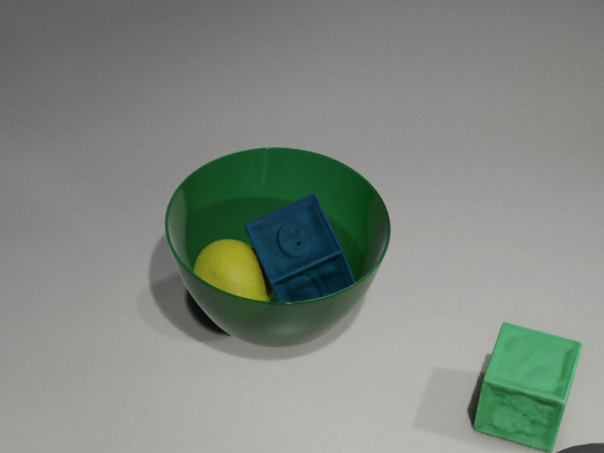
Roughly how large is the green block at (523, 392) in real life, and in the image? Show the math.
Actual span ≈ 7.5 cm
Edge pixels: (510, 440), (541, 332)
Span in the image = √((541 - 510)² + (440 - 332)²) = 112 px
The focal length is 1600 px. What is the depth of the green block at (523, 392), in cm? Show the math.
Depth = focal length × actual span / span in the image = 1600 × 7.5 / 112 = 107.1 cm
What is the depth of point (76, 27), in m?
1.36
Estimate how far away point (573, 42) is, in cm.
135.8
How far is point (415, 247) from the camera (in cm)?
119.1
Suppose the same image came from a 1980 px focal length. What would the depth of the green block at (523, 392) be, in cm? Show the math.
Depth = focal length × actual span / span in the image = 1980 × 7.5 / 112 = 132.6 cm
